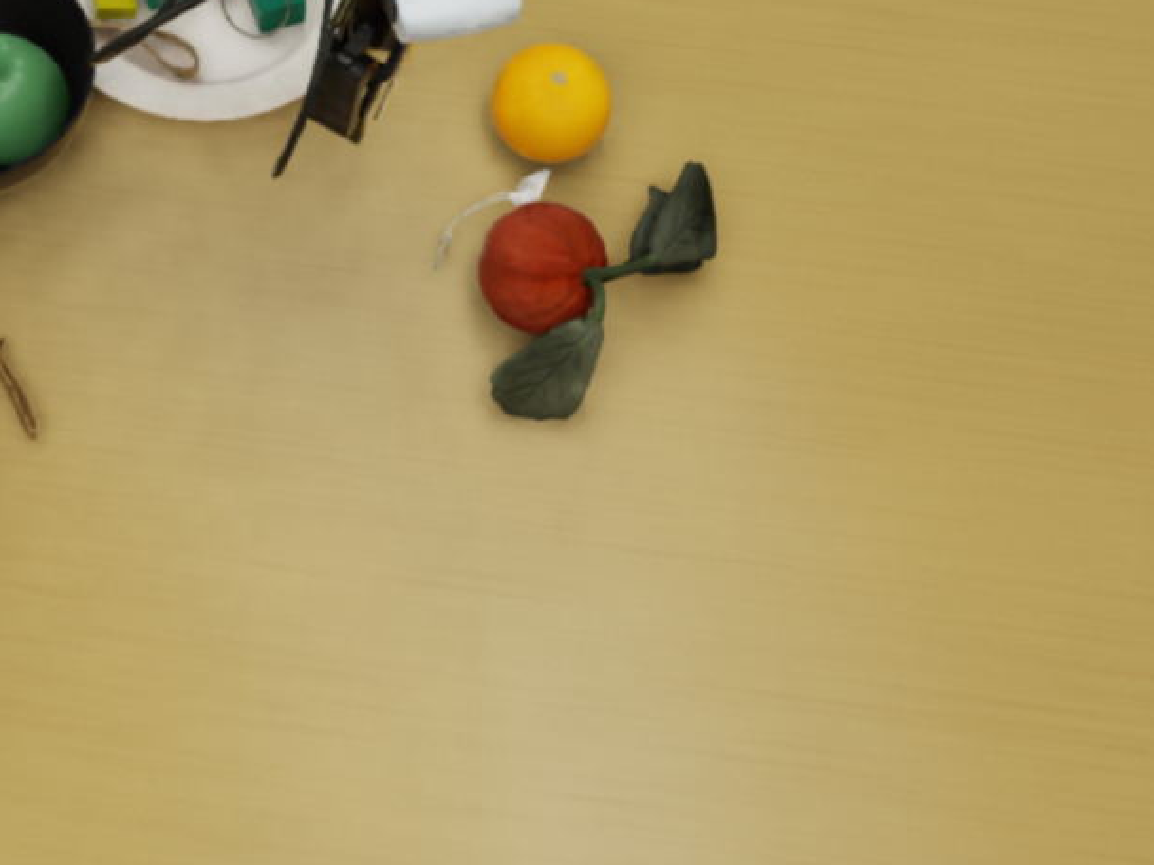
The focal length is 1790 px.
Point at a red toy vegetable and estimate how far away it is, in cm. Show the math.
Location: (522, 258)
Edges: (495, 314), (717, 237)
Apparent span = sqrt((717 - 495)**2 + (314 - 237)**2) = 235 px
Actual span ~ 14.9 cm
Distance from the camera = focal length * actual span / apparent span = 1790 * 14.9 / 235 = 113.5 cm
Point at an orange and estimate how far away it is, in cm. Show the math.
Location: (572, 105)
Edges: (492, 103), (613, 103)
Apparent span = 613 - 492 = 121 px
Actual span ~ 7.6 cm
Distance from the camera = focal length * actual span / apparent span = 1790 * 7.6 / 121 = 112.4 cm
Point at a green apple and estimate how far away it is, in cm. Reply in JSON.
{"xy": [8, 103], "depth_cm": 108.3}
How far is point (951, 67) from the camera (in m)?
1.209
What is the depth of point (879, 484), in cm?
107.7
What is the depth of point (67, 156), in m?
1.157
